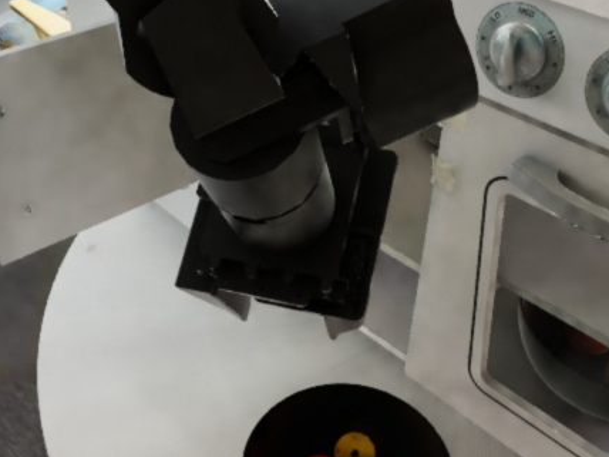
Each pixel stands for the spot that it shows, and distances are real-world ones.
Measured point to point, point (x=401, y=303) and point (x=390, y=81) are 18.6 inches apart.
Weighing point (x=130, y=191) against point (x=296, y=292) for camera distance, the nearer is point (x=296, y=292).
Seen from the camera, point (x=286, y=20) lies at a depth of 11.4 inches.
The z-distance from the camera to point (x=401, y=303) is 29.2 inches.
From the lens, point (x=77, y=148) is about 24.3 inches away.
